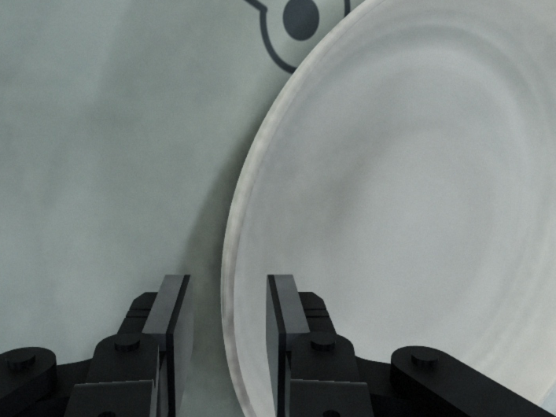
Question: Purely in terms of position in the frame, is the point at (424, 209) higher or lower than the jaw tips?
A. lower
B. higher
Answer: B.

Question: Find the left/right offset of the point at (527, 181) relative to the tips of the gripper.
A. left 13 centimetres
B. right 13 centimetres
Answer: B.

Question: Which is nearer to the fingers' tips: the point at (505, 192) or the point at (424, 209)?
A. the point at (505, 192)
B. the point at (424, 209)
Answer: B.

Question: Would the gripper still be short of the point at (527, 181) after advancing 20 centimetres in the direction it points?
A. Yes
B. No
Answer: B.

